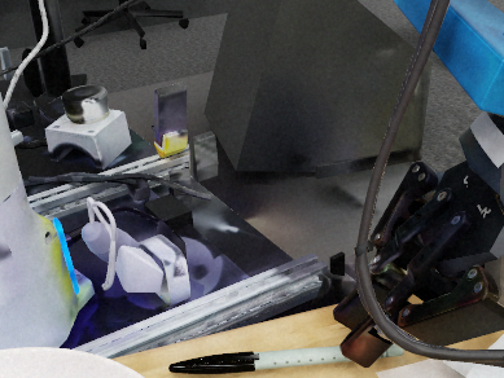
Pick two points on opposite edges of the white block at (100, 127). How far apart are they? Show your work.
Real span ≈ 9.1 cm
Opposite edges: (57, 120), (129, 132)
Span in the image = √((129 - 57)² + (132 - 120)²) = 73 px
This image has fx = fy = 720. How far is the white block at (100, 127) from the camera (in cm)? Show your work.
Depth = focal length × real span / span in the image = 720 × 9.1 / 73 = 89.8 cm
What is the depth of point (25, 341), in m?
0.572
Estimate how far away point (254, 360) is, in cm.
42.7
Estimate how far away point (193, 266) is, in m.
0.715
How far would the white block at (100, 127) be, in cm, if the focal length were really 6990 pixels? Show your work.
Depth = focal length × real span / span in the image = 6990 × 9.1 / 73 = 871.4 cm
